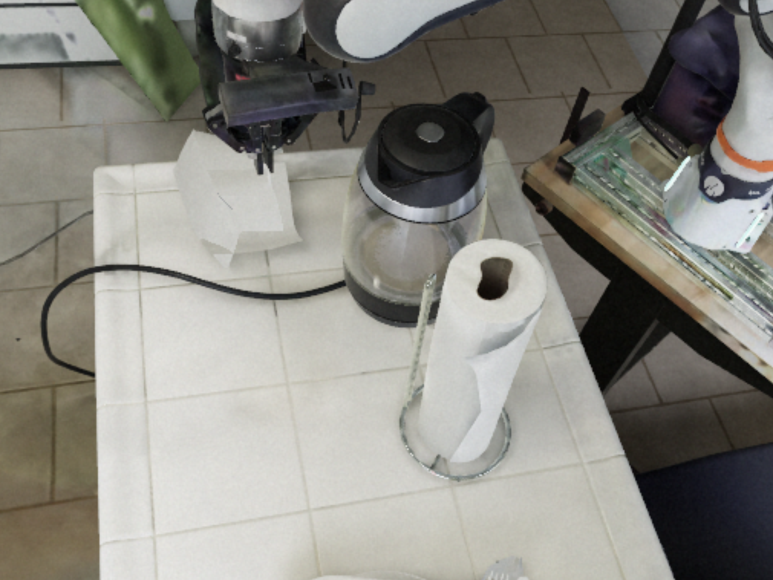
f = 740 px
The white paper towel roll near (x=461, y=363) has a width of 3.2 inches.
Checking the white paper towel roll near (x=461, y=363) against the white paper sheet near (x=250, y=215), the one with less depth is the white paper towel roll.
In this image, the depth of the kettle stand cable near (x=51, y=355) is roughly 39.9 inches.
